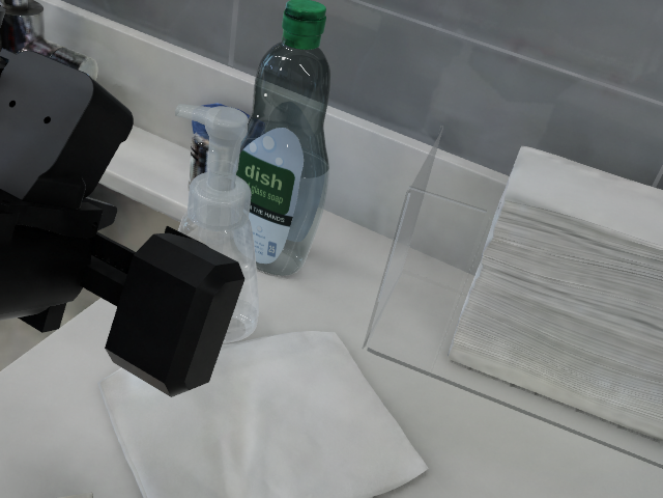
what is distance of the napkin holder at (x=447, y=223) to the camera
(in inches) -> 19.0 inches.
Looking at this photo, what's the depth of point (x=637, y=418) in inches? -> 21.1 inches.
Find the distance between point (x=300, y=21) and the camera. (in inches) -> 19.8 inches.
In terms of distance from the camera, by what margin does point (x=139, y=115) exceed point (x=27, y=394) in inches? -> 11.8 inches.
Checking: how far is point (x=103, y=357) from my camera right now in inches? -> 20.4 inches.
